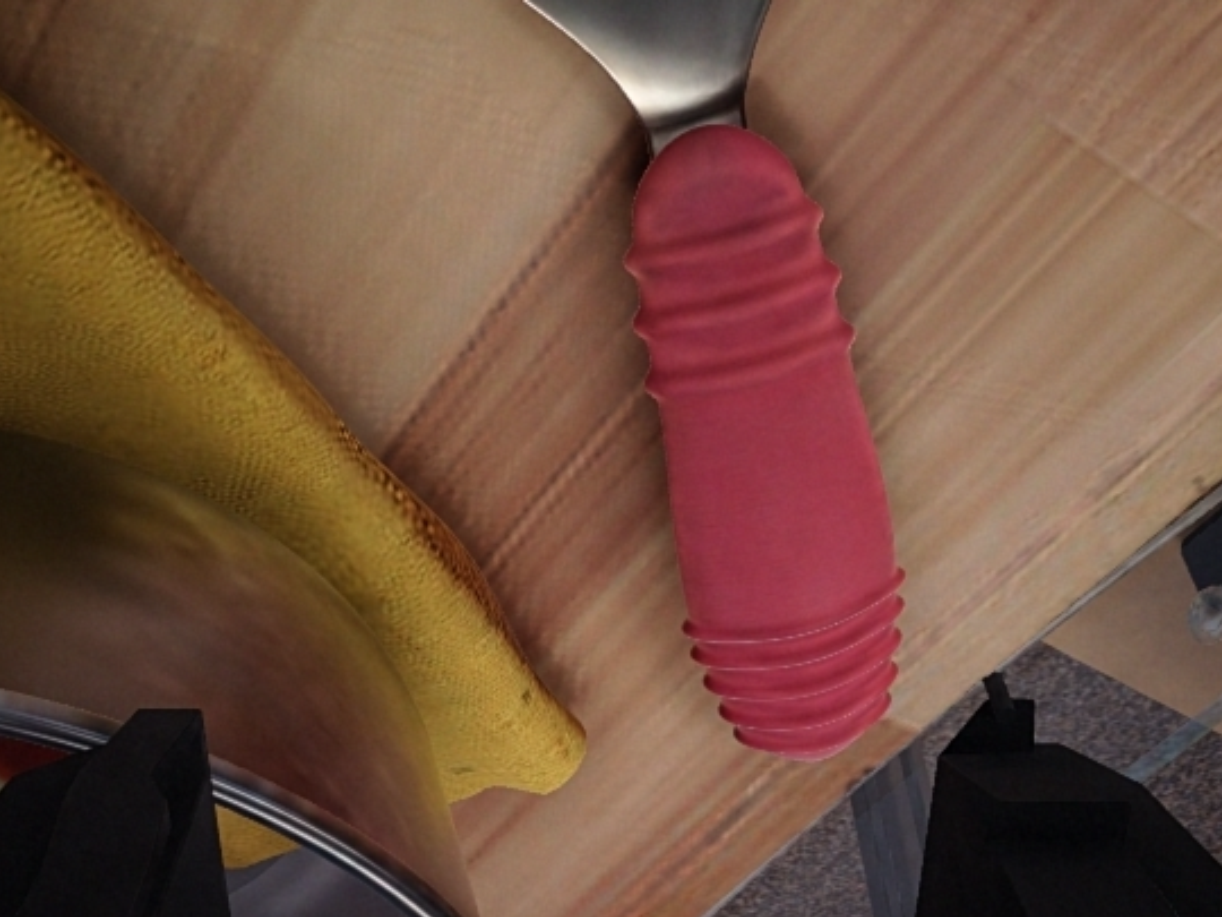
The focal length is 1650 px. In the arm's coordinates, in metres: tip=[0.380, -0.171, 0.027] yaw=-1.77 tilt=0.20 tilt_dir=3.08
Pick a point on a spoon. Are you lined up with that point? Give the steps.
Spoon: pixel (795, 406)
Spot straight below the gripper: (554, 247)
Gap right in the image ≈ 0.021 m
Gap up in the image ≈ -0.008 m
Image right, in the arm's axes = (cos(yaw), sin(yaw)) = (cos(-1.77), sin(-1.77)) = (-0.198, -0.980)
Image up, in the arm's axes = (-sin(yaw), cos(yaw)) = (0.980, -0.198)
Move = gap right · image right + gap up · image up = 0.021 · (-0.198, -0.980) + (-0.008) · (0.980, -0.198) = (-0.012, -0.019) m
Goal = tip + move = (0.380, -0.171) + (-0.012, -0.019) = (0.368, -0.190) m
Distance to move = √((-0.012)² + (-0.019)²) = 0.022 m
Lined up (within 0.02 m)? 0.022 ≥ 0.02, so no
